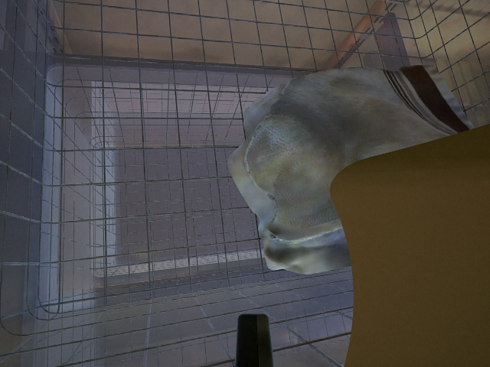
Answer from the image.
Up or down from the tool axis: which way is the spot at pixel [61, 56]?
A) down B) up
B)
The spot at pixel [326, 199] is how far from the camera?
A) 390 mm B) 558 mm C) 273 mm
C)
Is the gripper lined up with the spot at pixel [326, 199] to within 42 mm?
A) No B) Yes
A)
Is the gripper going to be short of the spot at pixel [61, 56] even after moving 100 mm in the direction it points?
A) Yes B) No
A)
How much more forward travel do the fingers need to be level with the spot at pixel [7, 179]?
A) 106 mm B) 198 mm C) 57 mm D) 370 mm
A)
